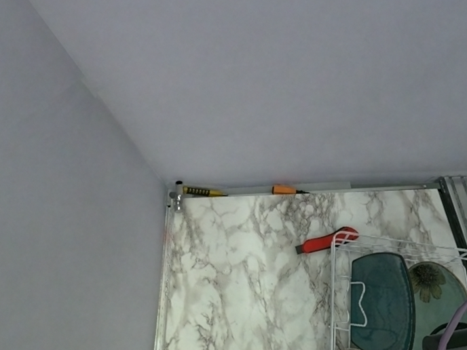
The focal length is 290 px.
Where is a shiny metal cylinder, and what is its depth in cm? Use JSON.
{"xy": [177, 210], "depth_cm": 77.0}
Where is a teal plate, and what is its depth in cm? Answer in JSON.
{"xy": [382, 273], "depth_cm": 58.4}
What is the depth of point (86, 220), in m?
0.425
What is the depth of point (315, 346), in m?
0.640
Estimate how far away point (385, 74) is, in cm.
44.2
